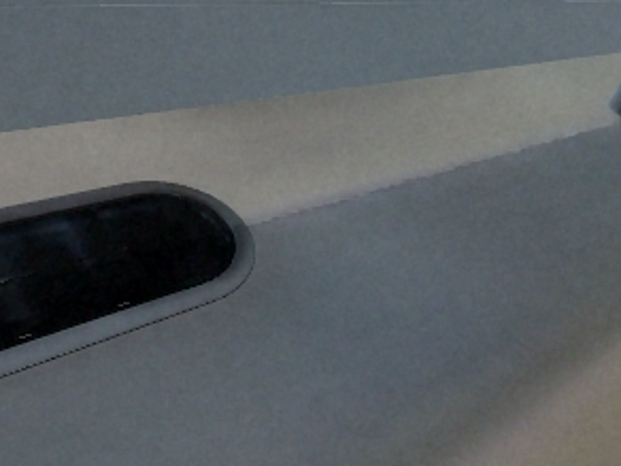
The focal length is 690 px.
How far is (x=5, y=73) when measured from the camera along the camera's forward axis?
18.0 centimetres

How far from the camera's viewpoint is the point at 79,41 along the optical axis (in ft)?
0.61

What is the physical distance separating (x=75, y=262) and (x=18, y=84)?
94 mm

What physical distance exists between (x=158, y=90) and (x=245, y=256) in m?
0.10

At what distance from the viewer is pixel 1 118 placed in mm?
188

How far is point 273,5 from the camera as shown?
21.6 centimetres

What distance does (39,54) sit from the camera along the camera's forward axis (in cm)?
18.1

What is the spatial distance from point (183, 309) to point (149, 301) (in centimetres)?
1.2

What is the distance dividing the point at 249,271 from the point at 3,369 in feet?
0.32

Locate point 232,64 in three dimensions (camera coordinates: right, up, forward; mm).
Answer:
(-25, 54, 223)

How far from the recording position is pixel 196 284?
27.3 cm

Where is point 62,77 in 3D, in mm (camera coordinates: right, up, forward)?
(-65, 42, 190)

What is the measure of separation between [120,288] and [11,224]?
4.9 centimetres

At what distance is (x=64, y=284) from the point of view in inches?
10.04

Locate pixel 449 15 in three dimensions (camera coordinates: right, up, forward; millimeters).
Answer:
(57, 90, 276)

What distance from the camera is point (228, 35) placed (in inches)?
8.41

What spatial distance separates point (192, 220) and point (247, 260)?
0.03m

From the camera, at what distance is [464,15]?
0.926 ft
